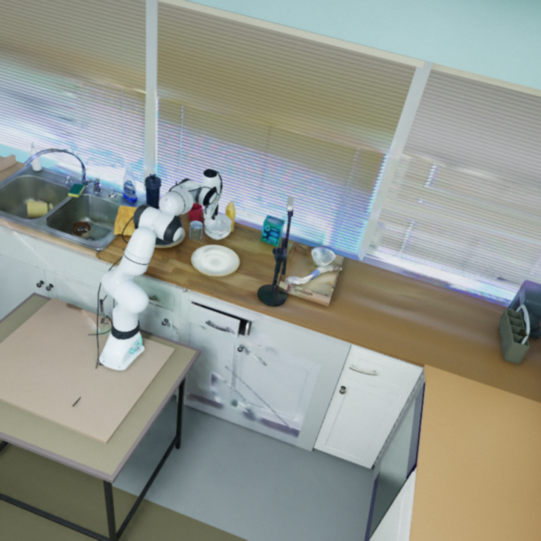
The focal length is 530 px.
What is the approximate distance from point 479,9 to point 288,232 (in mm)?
1242

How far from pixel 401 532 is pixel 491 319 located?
1.303 metres

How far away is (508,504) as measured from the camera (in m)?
2.020

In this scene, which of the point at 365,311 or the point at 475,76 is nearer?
the point at 475,76

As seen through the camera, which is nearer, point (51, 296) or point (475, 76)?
point (475, 76)

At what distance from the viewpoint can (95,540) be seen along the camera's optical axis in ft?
8.593

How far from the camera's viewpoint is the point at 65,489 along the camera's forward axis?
278.6 cm

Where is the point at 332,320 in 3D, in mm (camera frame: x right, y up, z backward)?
(312, -249, -2642)

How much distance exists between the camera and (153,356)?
8.073ft

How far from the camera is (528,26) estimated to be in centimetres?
217.4

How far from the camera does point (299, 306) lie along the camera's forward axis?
2679mm

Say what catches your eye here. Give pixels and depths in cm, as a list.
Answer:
- white plate (223, 258): 286.9 cm
- dish soap bottle (131, 184): 305.7 cm
- white cabinet door (286, 388): 288.9 cm
- grey caddy (514, 350): 255.1 cm
- drawer (372, 365): 259.9 cm

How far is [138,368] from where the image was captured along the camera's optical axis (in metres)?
2.390

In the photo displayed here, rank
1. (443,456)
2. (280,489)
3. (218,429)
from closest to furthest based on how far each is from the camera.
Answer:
1. (443,456)
2. (280,489)
3. (218,429)

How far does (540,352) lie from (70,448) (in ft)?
7.431

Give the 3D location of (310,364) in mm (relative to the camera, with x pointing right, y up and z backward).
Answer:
(204, -482, -2704)

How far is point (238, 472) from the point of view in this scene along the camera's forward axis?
9.856ft

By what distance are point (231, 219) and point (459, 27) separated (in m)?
1.486
